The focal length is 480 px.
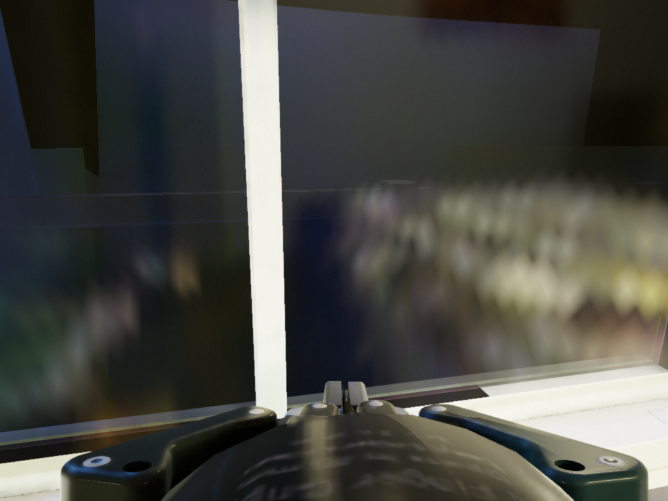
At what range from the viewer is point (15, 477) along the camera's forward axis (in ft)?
0.695

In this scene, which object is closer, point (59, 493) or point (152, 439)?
point (152, 439)

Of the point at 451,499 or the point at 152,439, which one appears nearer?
the point at 451,499

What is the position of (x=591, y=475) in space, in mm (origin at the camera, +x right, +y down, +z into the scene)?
(52, 46, 98)

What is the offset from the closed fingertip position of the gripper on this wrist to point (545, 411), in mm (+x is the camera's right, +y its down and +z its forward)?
(117, 30, 85)

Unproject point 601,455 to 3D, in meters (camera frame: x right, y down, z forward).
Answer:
(0.060, 0.046, 0.108)

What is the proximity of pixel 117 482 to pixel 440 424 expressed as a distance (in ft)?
0.234

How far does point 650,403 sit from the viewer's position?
28.7 centimetres

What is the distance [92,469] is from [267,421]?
1.91 inches

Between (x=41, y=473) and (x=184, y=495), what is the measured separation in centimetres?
20.7

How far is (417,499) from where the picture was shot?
0.132 feet

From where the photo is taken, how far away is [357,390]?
0.574 ft

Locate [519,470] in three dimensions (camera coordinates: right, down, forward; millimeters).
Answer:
(22, 26, 57)

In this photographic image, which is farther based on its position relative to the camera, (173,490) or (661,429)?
(661,429)

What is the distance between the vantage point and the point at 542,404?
274mm

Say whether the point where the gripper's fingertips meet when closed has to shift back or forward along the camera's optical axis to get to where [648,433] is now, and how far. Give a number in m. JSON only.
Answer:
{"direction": "forward", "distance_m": 0.068}

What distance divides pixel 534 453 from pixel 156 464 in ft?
0.279

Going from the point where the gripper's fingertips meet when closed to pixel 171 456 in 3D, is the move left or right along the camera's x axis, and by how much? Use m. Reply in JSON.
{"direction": "left", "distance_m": 0.043}

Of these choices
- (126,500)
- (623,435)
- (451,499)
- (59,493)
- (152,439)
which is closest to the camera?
(451,499)

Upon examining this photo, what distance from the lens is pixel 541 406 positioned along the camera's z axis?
275 mm

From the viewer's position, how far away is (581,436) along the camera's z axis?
0.842 feet

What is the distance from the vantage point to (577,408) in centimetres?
28.2

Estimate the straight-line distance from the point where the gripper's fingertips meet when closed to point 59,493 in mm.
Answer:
135

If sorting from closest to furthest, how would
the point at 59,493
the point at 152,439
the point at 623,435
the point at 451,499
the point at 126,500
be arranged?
the point at 451,499, the point at 126,500, the point at 152,439, the point at 59,493, the point at 623,435

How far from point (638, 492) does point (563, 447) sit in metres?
0.016

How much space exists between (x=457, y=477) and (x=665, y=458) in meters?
0.286

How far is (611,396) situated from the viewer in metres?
0.286
